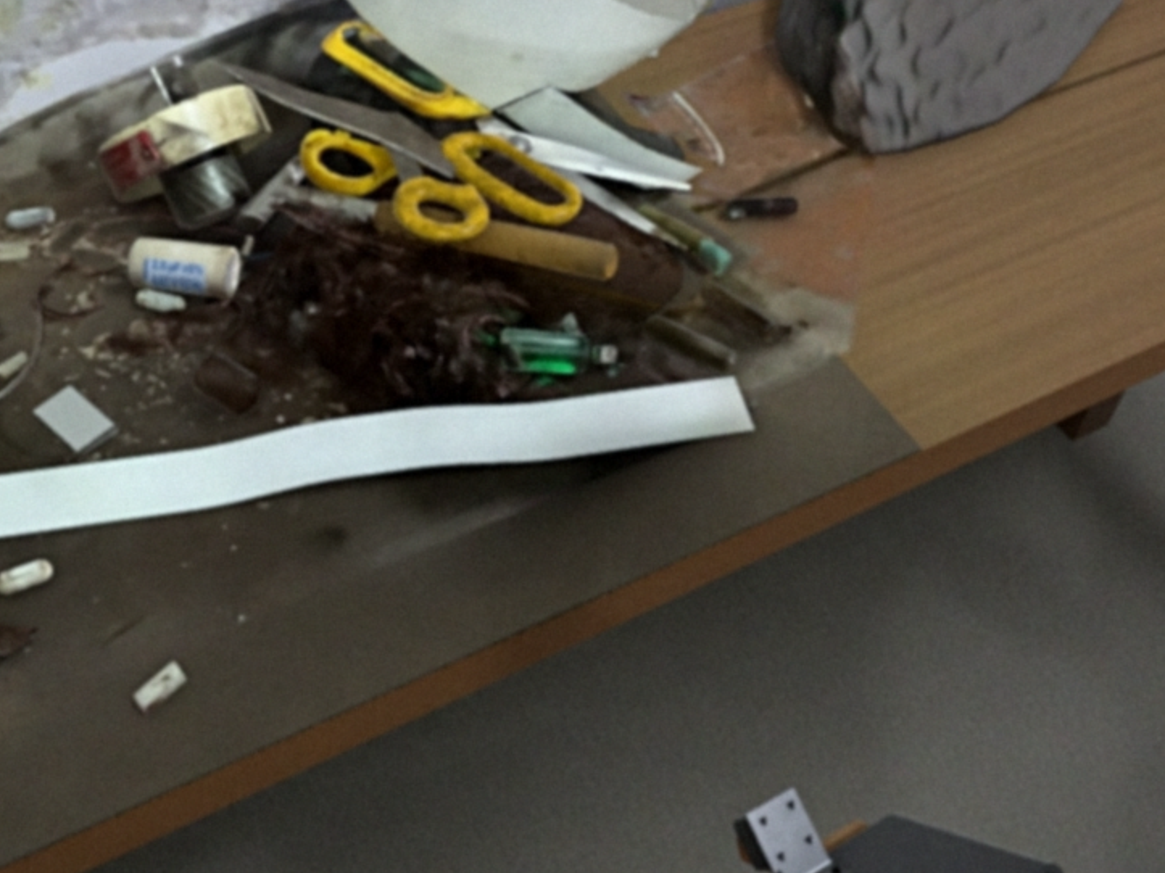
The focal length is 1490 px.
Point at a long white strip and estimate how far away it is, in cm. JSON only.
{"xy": [427, 438], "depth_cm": 80.9}
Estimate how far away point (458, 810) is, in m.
1.462
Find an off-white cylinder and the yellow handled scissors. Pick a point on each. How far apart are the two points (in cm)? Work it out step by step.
Off-white cylinder: pixel (176, 268), depth ≈ 87.0 cm
Yellow handled scissors: pixel (358, 118), depth ≈ 90.5 cm
Gap across the image ≈ 13.9 cm
Depth gap = 90.5 − 87.0 = 3.5 cm
Distance = √(gap across the image² + depth gap²) = √(13.9² + 3.5²) = 14.3 cm
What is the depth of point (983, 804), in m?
1.487
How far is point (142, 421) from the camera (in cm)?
82.4
